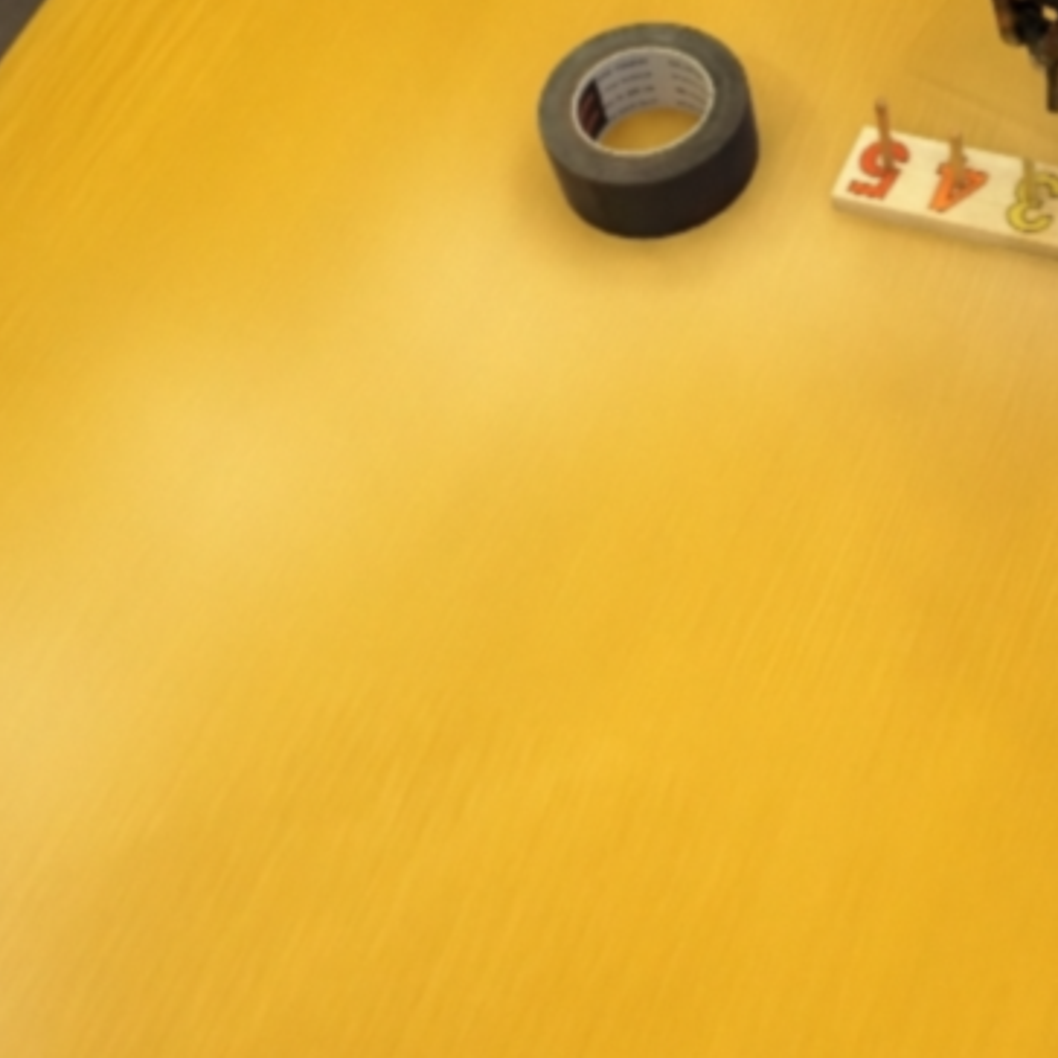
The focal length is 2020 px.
Input: What's the z-distance of the black tape roll from the camera? In inches, please. Answer in a sentence.
Output: From the lens, the black tape roll is about 45.3 inches away.
Input: how wide the black tape roll is? In inches, please. Answer in a sentence.
Output: The width of the black tape roll is 4.6 inches.
